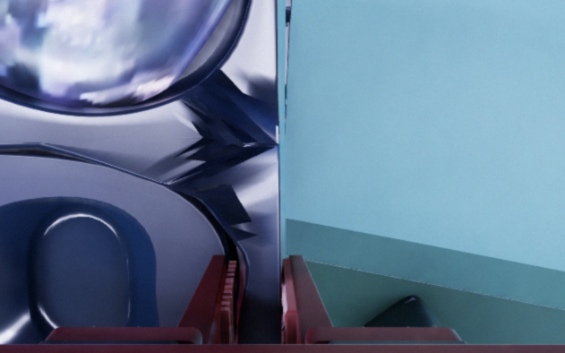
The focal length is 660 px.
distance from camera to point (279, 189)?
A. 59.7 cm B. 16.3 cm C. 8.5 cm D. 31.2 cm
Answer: B
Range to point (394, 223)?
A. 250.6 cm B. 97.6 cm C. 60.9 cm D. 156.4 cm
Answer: C
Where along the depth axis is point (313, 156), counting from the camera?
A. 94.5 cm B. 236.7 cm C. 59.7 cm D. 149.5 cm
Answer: C
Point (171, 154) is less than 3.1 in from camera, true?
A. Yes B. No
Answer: B
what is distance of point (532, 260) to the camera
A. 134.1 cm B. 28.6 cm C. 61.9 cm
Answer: C
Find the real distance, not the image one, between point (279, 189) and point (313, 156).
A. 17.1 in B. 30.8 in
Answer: A
